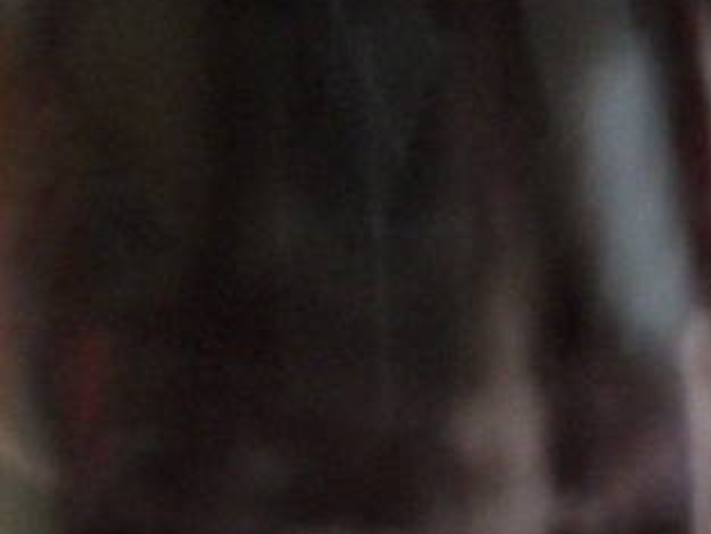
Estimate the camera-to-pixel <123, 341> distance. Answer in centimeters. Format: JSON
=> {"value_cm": 2.4}
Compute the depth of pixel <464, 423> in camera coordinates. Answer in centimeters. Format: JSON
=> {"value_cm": 2.3}
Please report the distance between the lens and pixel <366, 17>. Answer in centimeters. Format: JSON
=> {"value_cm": 2.0}
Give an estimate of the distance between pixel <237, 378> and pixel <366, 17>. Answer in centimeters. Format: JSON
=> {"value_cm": 1.3}
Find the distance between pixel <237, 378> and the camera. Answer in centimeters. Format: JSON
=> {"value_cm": 2.3}
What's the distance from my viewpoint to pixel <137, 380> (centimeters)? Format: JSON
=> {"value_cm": 2.5}
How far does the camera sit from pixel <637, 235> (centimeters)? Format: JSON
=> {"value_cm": 2.3}
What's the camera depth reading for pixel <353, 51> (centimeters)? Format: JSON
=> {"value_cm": 2.0}
